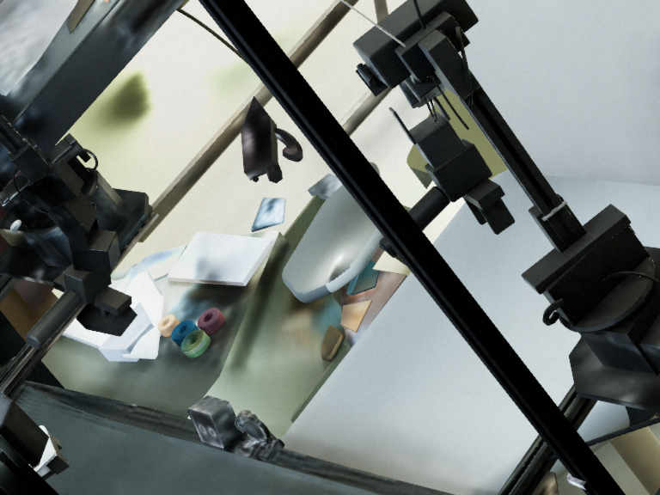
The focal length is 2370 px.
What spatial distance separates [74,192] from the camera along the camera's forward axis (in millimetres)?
2725

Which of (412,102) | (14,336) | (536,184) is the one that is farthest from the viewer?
(14,336)

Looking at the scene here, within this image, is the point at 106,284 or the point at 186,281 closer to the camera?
the point at 106,284

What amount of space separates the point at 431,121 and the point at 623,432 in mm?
399

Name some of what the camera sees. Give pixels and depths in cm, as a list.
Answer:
- white board [212, 253]: 319.7 cm
- maroon ring [207, 323]: 306.6 cm
- green ring [189, 345]: 305.3 cm

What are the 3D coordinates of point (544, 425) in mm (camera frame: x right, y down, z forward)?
(174, 145, 1922)

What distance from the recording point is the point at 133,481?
99.76 inches

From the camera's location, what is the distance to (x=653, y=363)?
6.980 ft

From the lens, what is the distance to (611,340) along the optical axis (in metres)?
2.132

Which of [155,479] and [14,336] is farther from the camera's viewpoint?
[14,336]

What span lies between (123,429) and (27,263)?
16.17 inches

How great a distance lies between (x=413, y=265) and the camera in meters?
1.835

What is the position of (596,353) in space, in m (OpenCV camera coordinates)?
(0.245, 0.097, 2.172)

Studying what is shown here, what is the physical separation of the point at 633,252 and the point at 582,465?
0.857 ft

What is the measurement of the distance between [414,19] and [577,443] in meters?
0.394

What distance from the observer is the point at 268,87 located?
173.1 cm

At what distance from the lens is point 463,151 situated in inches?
91.90

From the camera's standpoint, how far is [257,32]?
170.1cm
